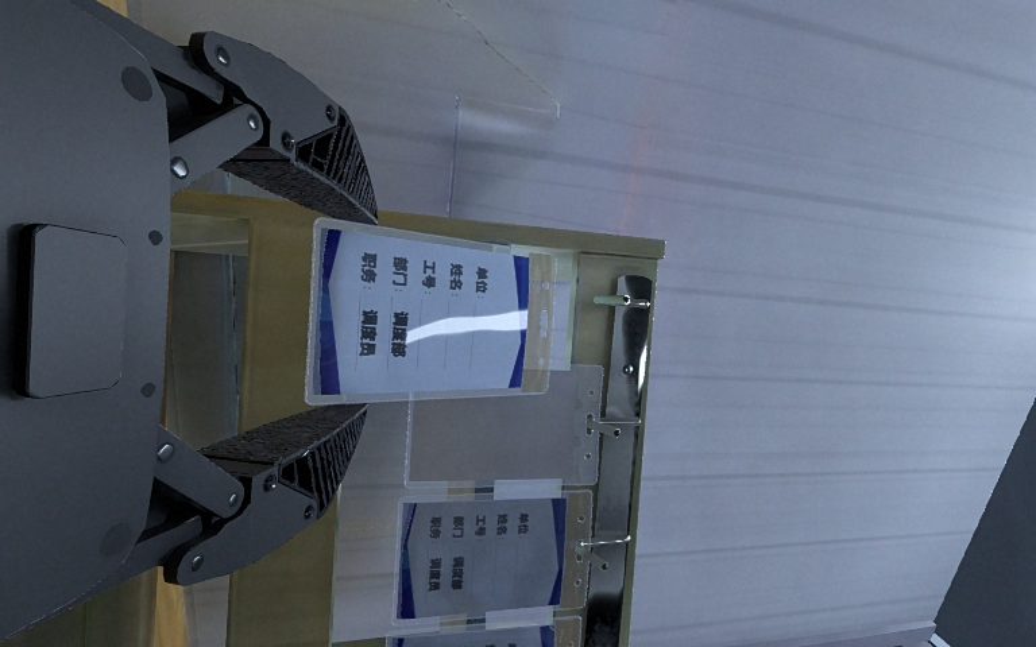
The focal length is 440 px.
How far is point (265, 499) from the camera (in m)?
0.12
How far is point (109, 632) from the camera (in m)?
0.34
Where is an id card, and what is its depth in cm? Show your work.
Location: (464, 570)
Opposite edges: (395, 561), (577, 554)
Size in pixels = √((577 − 395)² + (561 − 554)²) = 182 px
True size ≈ 10.9 cm
Depth = focal length × true size / size in pixels = 440 × 10.9 / 182 = 26.4 cm
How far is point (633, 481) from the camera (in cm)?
29.8
